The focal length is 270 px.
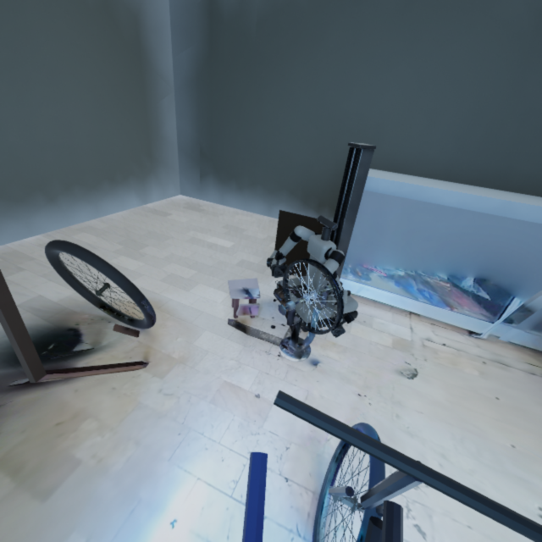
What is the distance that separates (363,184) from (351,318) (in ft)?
2.770

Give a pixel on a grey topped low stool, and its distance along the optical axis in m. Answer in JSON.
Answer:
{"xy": [249, 291], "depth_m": 1.933}

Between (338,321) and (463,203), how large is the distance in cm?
127.1

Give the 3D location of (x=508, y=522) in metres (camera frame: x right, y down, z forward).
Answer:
(0.367, 0.389, 0.424)

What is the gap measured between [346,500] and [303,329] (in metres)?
1.042

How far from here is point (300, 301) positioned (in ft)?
4.777

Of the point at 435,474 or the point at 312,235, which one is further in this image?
the point at 312,235

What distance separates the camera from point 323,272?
4.427 ft

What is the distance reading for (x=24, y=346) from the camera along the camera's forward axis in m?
1.233

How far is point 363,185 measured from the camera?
5.646 feet

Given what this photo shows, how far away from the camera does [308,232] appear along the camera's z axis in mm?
1950

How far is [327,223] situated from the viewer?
177.0 cm

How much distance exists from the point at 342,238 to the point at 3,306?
5.847 ft

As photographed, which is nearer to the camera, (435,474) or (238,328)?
(435,474)

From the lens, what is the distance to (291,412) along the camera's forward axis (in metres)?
0.479

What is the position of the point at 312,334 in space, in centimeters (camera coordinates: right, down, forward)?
(25.4, 39.6, 169.9)

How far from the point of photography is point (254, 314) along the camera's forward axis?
1960 millimetres

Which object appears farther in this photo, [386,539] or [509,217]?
[509,217]
